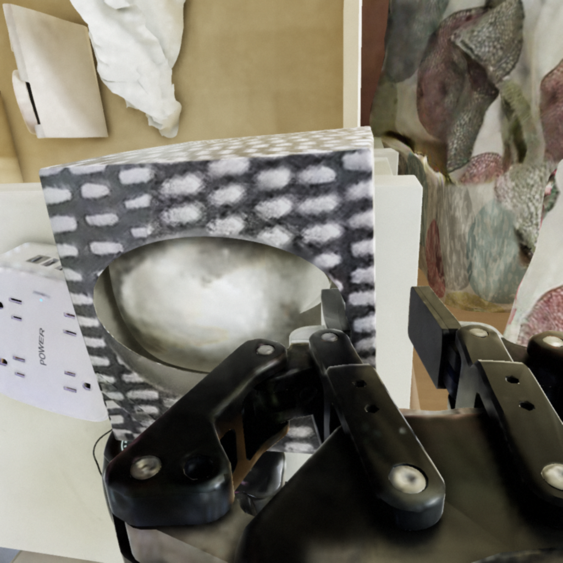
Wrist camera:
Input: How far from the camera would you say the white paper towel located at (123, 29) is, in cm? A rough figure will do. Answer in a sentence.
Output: The white paper towel located at (123, 29) lies at roughly 36 centimetres from the camera.
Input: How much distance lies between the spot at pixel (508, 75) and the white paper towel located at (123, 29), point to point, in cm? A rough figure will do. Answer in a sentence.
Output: Taking depth into account, the spot at pixel (508, 75) and the white paper towel located at (123, 29) are 36 centimetres apart.
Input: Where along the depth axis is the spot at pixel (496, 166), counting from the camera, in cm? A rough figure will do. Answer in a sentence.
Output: From the lens, the spot at pixel (496, 166) is about 44 centimetres away.
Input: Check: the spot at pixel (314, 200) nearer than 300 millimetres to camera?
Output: yes
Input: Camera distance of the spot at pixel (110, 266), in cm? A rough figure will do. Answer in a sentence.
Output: Relative to the camera, the spot at pixel (110, 266) sits at a depth of 18 centimetres.
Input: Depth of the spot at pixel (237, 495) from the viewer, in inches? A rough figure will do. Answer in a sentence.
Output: Relative to the camera, the spot at pixel (237, 495) sits at a depth of 12 inches.
